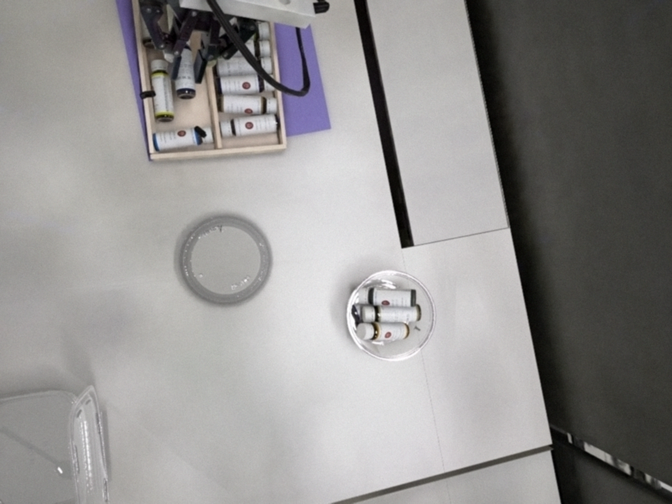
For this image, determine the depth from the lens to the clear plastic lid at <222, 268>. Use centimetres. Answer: 68.5 cm
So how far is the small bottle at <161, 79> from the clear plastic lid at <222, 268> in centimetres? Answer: 26.4 cm
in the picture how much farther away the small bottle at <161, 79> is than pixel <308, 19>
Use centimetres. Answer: 15.6 cm
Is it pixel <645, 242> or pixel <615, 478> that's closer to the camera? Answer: pixel <645, 242>
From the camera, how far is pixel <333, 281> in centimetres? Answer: 71.1 cm
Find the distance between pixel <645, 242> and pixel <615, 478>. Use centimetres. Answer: 34.3 cm
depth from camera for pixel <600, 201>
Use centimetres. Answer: 59.9 cm
